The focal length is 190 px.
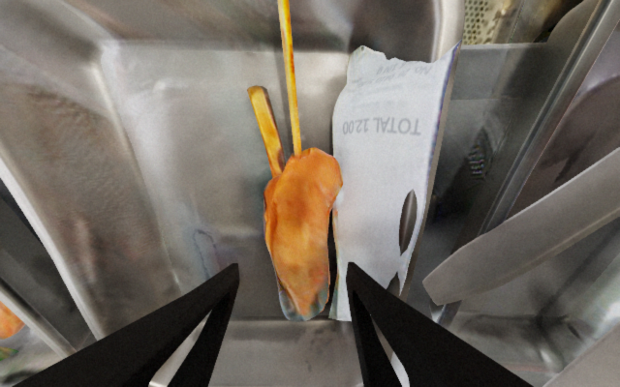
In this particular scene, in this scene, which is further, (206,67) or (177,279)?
(177,279)

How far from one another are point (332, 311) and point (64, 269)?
0.620 ft

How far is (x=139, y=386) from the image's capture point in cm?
4.6

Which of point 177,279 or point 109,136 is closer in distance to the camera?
point 109,136

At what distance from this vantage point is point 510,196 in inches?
4.18

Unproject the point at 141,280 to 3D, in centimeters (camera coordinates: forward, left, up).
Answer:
(14.4, 12.9, -6.7)

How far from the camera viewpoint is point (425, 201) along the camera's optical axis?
8.7 cm

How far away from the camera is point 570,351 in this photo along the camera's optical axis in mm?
178

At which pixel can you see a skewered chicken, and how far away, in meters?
(311,198), 0.117 meters

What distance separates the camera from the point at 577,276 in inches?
6.89

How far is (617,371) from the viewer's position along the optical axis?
0.14 metres

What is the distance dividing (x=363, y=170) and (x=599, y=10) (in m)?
0.11

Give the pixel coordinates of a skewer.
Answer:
[284, 12]

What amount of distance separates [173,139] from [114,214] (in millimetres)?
63

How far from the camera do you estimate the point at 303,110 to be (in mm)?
119

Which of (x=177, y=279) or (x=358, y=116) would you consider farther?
(x=177, y=279)

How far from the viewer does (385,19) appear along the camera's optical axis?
0.275ft

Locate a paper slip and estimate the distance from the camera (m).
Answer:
(395, 127), 0.084 m

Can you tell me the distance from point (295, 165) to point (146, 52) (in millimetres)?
106

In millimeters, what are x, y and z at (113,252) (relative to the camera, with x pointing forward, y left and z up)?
(126, 131, -39)
